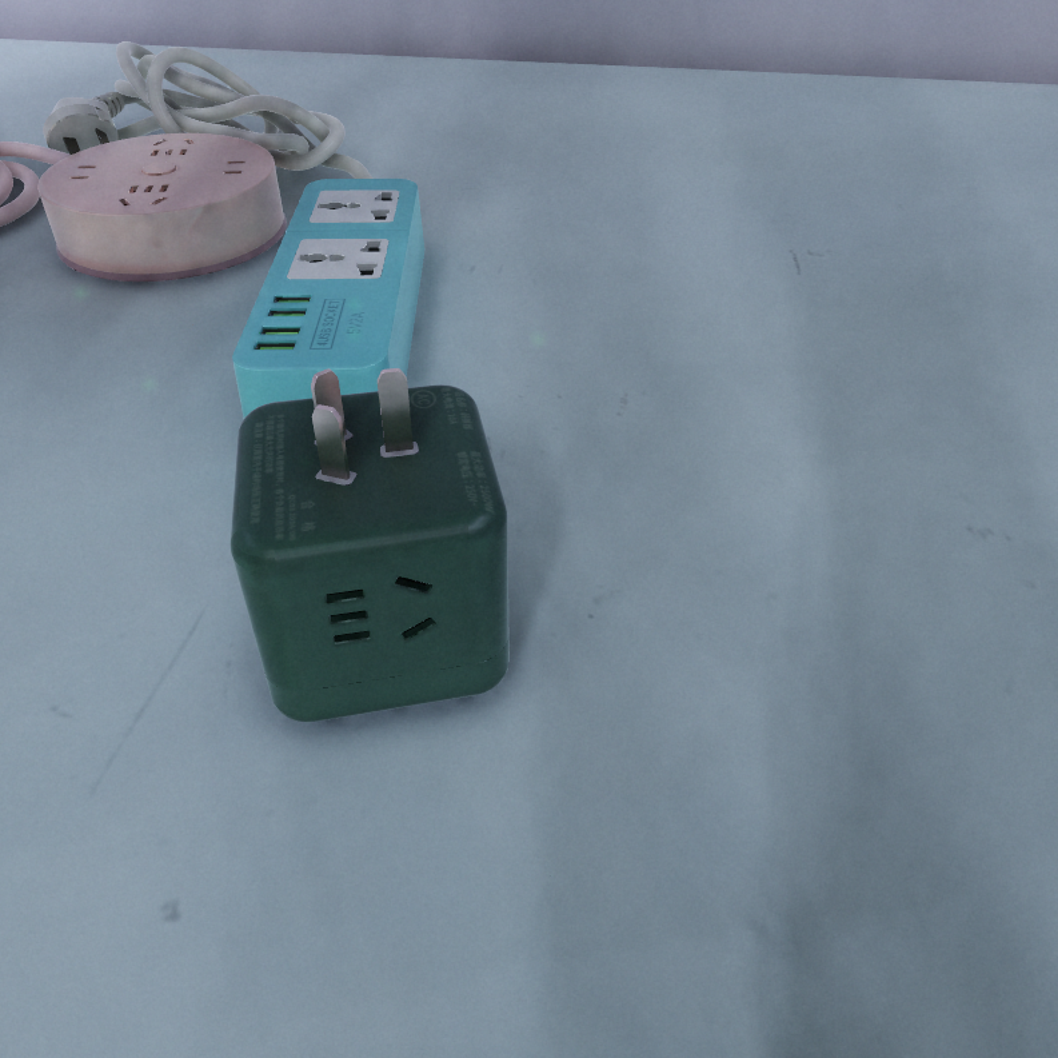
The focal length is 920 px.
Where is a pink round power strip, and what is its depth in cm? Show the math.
Location: (144, 210)
Edge pixels: (52, 229), (278, 184)
Apparent size = √((278 - 52)² + (229 - 184)²) = 230 px
Actual size ≈ 9.7 cm
Depth = focal length · actual size / apparent size = 920 · 9.7 / 230 = 38.8 cm
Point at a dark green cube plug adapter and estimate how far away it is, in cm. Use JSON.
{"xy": [388, 506], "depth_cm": 19.1}
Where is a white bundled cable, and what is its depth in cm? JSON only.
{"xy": [63, 132], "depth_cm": 47.3}
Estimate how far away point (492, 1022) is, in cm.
16.8
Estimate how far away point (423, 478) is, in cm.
19.8
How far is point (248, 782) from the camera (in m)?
0.206
